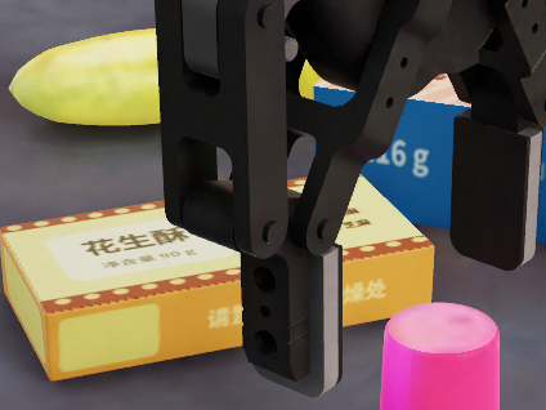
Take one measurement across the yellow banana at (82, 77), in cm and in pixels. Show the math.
Actual size ≈ 3.1 cm
Edges: (81, 40), (85, 124)
Apparent size = √((85 − 81)² + (124 − 40)²) = 84 px
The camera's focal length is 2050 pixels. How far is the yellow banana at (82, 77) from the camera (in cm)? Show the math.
Distance from the camera = focal length × actual size ÷ apparent size = 2050 × 3.1 ÷ 84 = 75.7 cm
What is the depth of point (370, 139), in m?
0.436
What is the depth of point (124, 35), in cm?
74.8
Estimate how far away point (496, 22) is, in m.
0.470
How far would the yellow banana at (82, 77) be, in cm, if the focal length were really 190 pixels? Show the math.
Distance from the camera = focal length × actual size ÷ apparent size = 190 × 3.1 ÷ 84 = 7.0 cm
